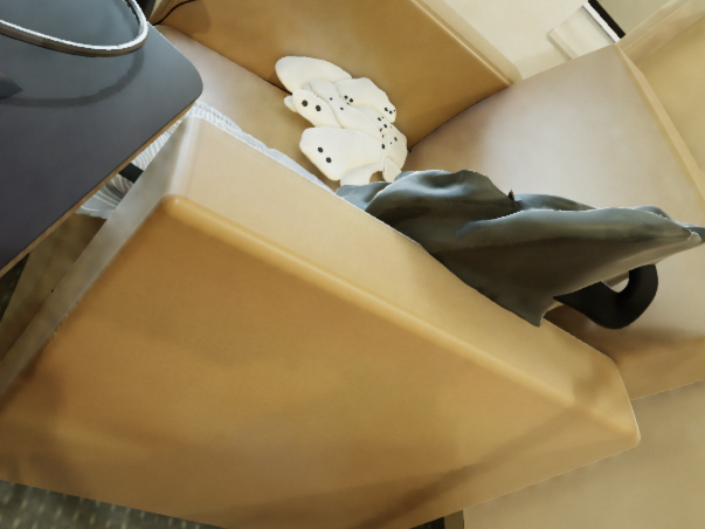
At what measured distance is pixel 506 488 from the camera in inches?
32.00

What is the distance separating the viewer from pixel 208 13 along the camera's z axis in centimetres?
99.3

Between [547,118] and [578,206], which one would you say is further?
[547,118]

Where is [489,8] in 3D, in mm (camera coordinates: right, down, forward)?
(274, -513, 1218)

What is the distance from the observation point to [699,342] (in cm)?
72.3

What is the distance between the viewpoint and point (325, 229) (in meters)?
0.496

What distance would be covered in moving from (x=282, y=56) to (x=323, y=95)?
11.4cm

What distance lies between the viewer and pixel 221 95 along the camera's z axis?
93.1 cm

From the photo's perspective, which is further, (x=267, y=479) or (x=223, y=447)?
(x=267, y=479)

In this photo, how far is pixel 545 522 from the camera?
90.1 cm

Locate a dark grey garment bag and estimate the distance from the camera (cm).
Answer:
(534,275), 59.5 cm

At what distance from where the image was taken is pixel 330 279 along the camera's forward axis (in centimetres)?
47.4

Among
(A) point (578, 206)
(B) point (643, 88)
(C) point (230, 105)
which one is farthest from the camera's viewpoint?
(B) point (643, 88)

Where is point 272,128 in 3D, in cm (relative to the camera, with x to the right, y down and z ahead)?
(-12.6, -21.6, 96.2)

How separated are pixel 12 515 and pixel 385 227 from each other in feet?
2.128

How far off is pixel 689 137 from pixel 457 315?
0.732m

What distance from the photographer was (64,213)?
11.17 inches

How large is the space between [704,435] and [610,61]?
0.615 m
